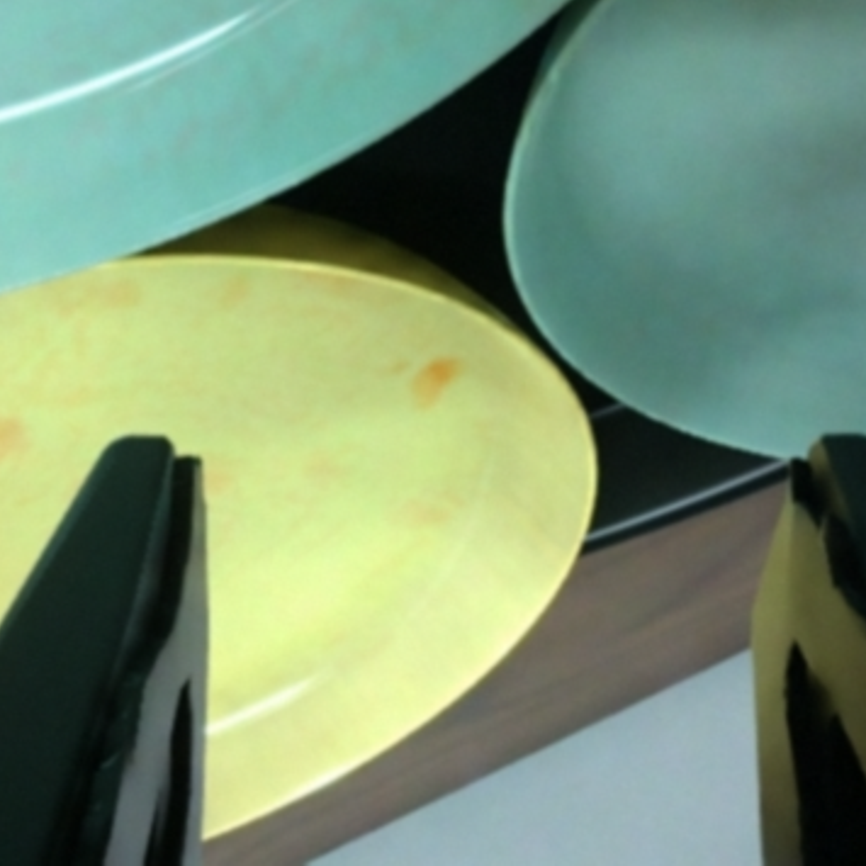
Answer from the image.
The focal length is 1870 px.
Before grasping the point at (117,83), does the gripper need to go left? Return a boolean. True
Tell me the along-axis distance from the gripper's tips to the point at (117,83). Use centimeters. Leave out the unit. 9.9
